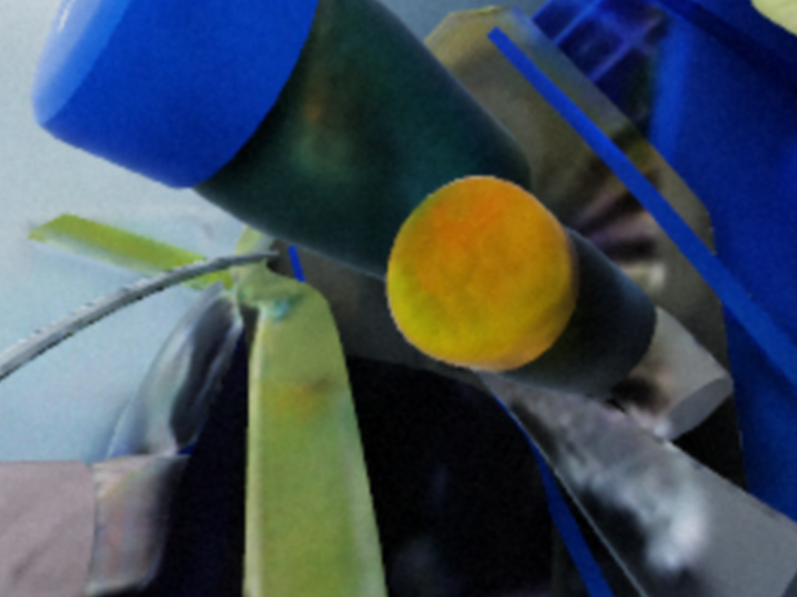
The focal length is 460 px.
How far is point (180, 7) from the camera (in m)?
0.078
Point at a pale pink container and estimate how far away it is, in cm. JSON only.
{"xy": [65, 565], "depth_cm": 16.9}
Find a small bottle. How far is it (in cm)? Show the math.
Pixel: (474, 268)
Endpoints: (465, 366), (569, 230)
Apparent size = √((569 - 465)² + (366 - 230)²) = 171 px
Real size ≈ 3.2 cm
Distance from the camera = focal length · real size / apparent size = 460 · 3.2 / 171 = 8.6 cm
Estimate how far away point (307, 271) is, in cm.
24.0
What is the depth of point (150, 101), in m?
0.085
